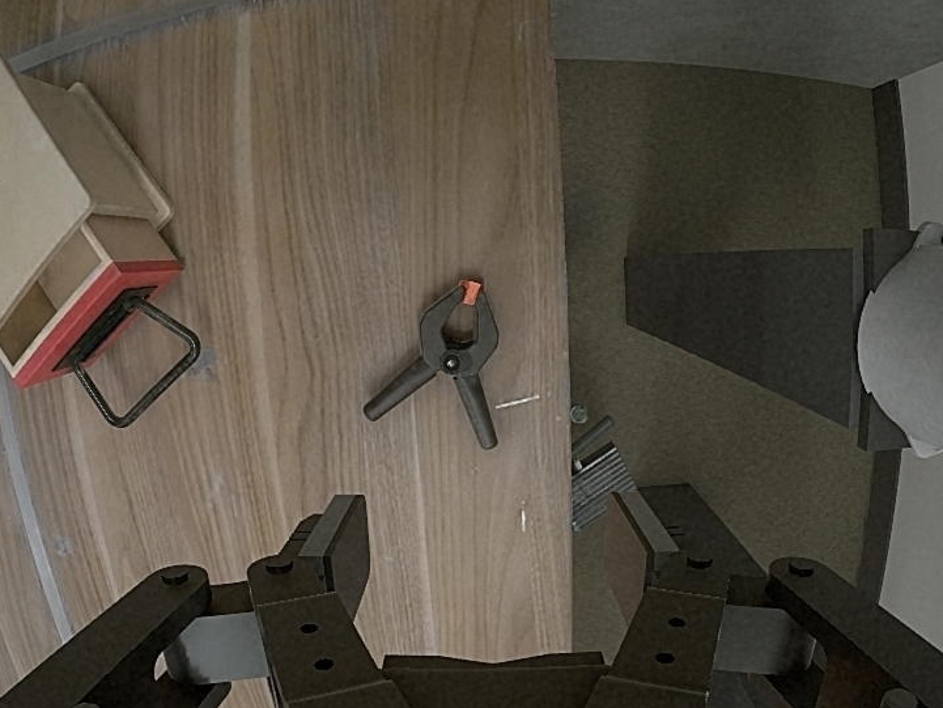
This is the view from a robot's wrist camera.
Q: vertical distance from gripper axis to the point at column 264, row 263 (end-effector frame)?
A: 2.7 in up in the wrist view.
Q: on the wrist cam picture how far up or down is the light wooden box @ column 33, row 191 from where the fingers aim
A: 4.9 in up relative to the gripper axis.
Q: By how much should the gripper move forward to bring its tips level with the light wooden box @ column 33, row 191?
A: Roughly 7.5 in ahead of the tips.
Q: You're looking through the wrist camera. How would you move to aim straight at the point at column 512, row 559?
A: Correction is 0.9 in to the right and 6.0 in down.
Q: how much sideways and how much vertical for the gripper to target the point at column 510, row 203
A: Just 0.8 in to the right and 4.1 in up.
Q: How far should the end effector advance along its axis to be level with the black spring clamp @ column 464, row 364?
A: Looks like 10.6 in.
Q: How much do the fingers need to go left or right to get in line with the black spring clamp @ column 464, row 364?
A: Roughly 0.4 in to the left for the black spring clamp @ column 464, row 364.
